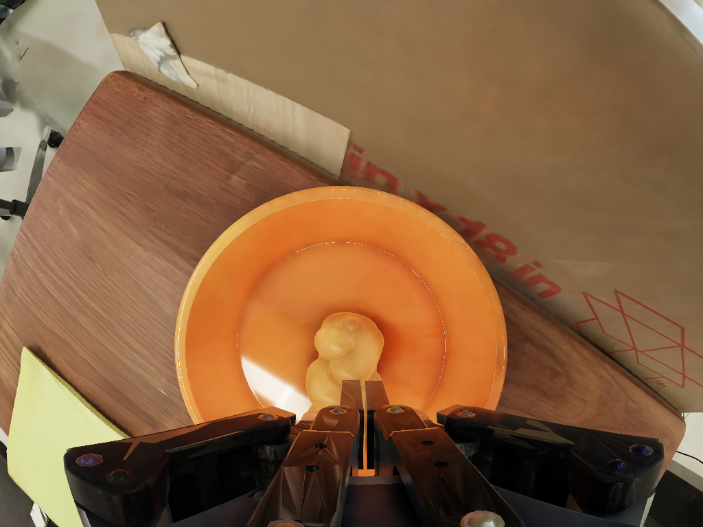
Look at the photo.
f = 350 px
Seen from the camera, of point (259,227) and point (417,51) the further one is point (259,227).
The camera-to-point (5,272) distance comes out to 7.8 in.
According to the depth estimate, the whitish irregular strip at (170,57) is 7.3 in from the camera.
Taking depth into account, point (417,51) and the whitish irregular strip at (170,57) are 6.7 in apart.
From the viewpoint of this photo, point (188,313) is 6.1 in away.
